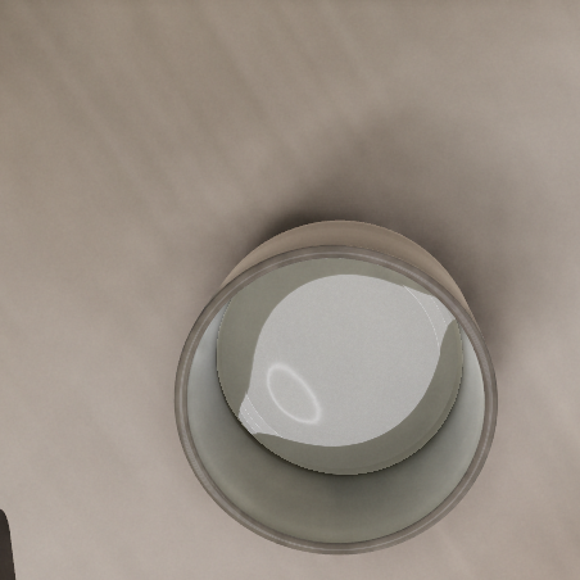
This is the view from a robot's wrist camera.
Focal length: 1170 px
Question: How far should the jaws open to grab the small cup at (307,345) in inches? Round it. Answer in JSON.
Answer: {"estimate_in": 2}

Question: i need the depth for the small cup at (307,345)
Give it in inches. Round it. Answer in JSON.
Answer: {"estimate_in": 9}

